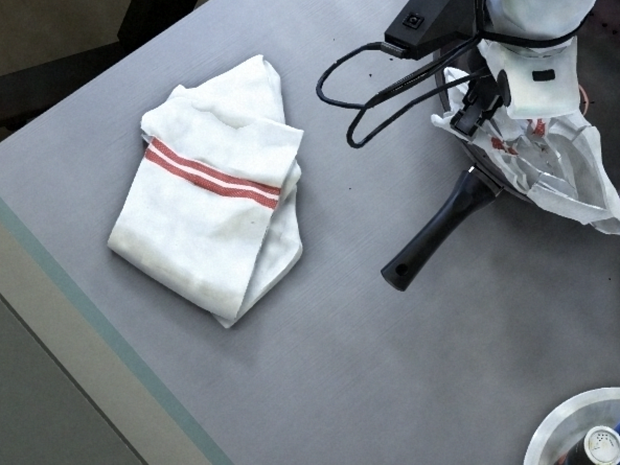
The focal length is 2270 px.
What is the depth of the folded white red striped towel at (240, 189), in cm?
224.6
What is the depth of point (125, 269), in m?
2.185
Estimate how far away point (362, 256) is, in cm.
226.8
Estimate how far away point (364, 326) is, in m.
2.234
